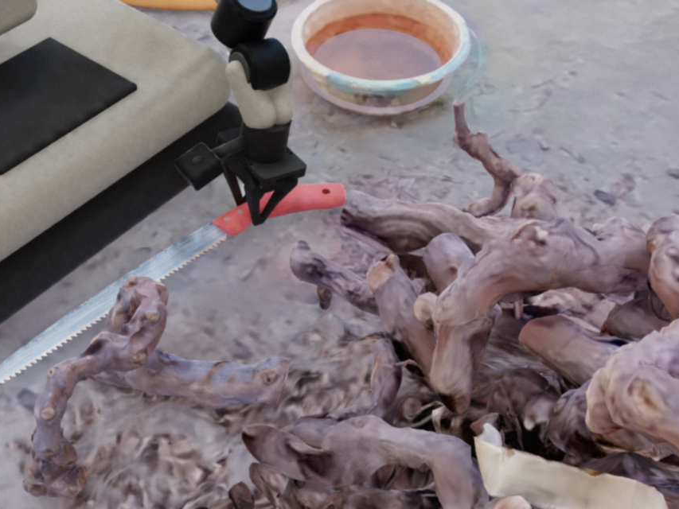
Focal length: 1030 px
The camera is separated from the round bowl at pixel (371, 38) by 1553 mm.
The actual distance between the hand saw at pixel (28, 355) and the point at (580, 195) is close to 728 mm.
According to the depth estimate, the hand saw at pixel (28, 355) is 1096 mm from the camera.
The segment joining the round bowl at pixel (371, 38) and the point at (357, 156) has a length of 248 mm.
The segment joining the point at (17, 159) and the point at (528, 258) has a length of 568 mm.
